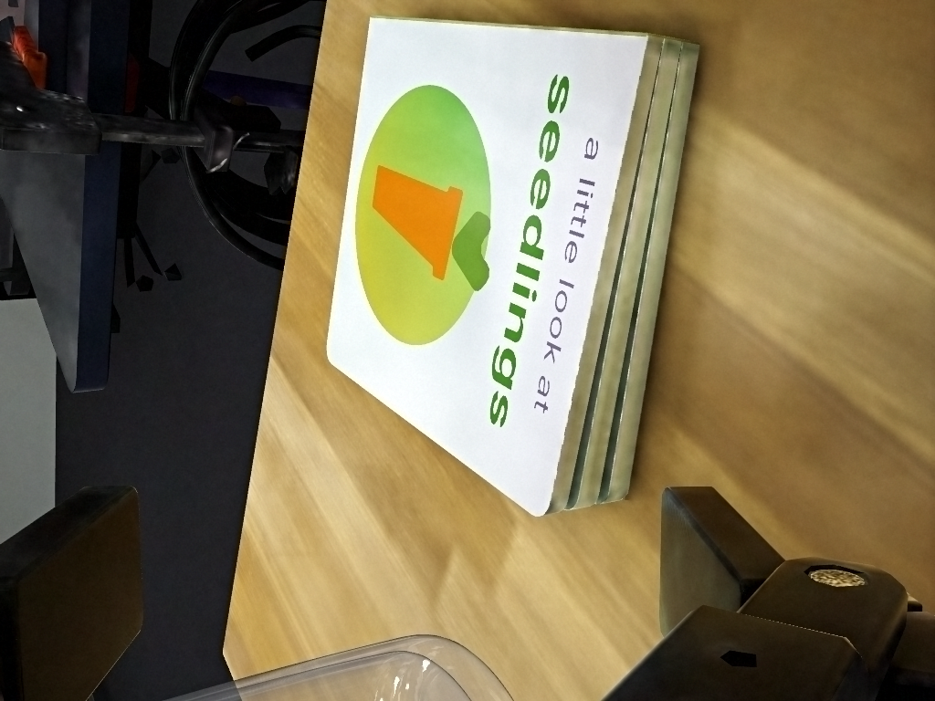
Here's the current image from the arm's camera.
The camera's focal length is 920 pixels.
The point at 15,113 is located 33 centimeters from the end effector's fingertips.
Aligning the TCP with the point at 520,280 requires a shift to the right.
Expressed in the hand's own frame, the displacement to the point at 462,572 is 1 centimeter right, 5 centimeters down and 10 centimeters forward.
